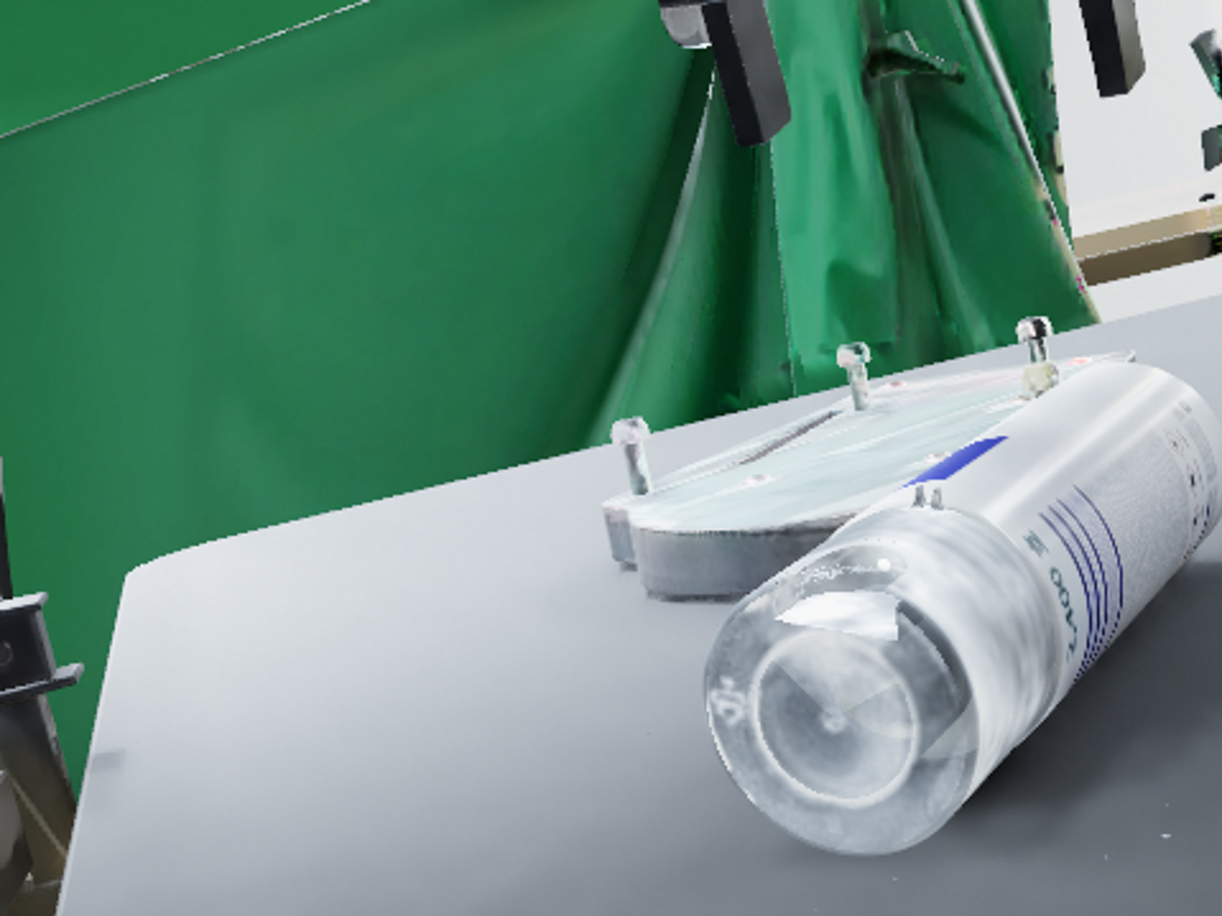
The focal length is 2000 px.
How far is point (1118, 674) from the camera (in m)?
0.480
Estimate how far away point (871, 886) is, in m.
0.380
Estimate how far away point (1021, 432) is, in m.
0.483
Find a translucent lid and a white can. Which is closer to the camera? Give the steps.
Translucent lid: pixel (886, 713), depth ≈ 38.2 cm
White can: pixel (1088, 478), depth ≈ 46.6 cm
Compare the depths: 38.2 < 46.6
Closer: translucent lid
